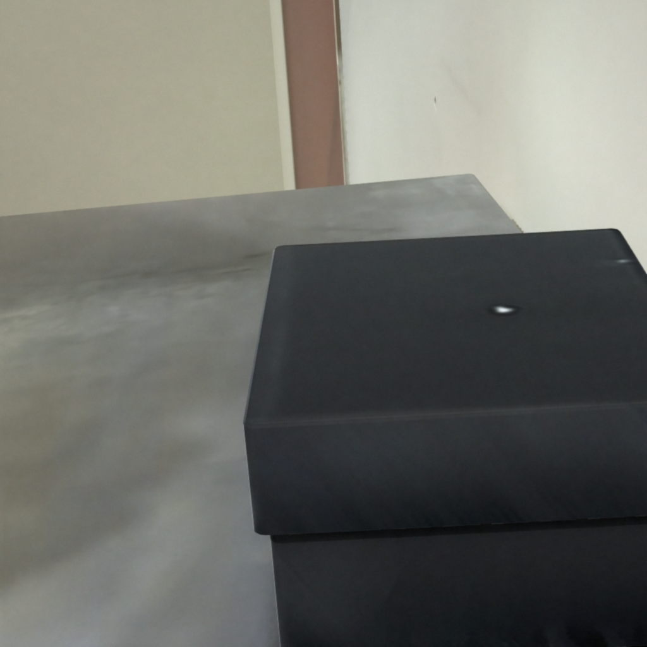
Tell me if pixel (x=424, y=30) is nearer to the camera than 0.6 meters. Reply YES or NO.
NO
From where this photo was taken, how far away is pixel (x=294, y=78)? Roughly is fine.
Close to 2.00 meters.
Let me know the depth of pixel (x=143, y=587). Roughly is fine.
Roughly 0.29 meters.
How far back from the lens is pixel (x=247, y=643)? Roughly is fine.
The depth is 0.27 meters.
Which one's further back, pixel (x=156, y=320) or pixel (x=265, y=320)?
Pixel (x=156, y=320) is the more distant one.
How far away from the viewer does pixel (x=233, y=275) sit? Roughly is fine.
0.48 meters, roughly.
